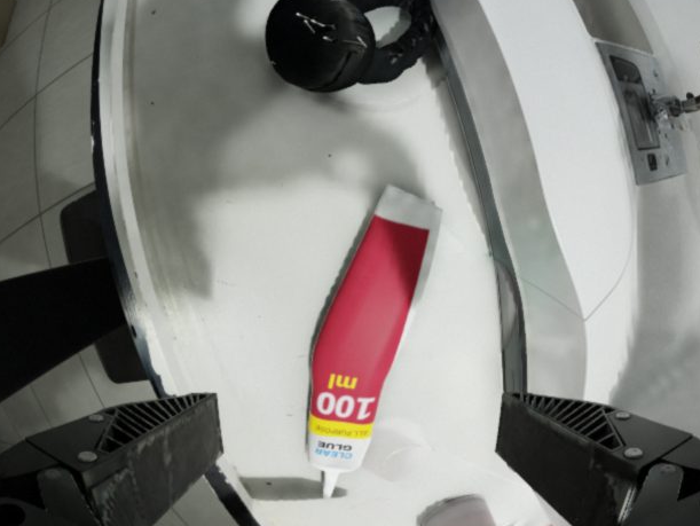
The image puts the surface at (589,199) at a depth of 11 centimetres.
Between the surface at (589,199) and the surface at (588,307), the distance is 5 centimetres.
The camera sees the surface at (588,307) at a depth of 12 centimetres.
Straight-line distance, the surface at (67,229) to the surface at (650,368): 115 centimetres.
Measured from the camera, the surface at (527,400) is 9 centimetres away.
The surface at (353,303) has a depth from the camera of 18 centimetres.
